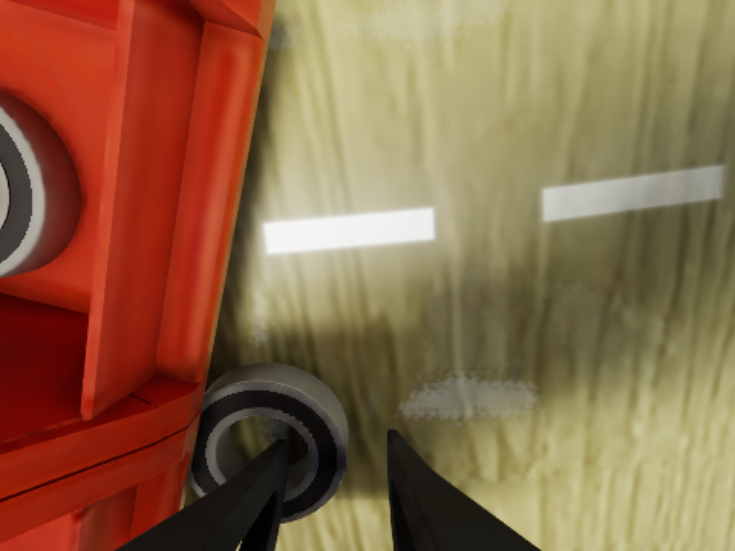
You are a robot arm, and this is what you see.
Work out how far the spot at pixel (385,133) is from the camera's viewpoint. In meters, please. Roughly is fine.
Roughly 0.10 m from the viewpoint.
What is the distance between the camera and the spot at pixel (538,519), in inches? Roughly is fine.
5 in, roughly.
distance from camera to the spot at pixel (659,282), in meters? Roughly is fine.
0.11 m, roughly.
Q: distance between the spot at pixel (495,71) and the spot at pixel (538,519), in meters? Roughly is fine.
Roughly 0.16 m in a straight line.
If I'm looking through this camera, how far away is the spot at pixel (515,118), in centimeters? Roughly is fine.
Approximately 10 cm.
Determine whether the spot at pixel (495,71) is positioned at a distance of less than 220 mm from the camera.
Yep.
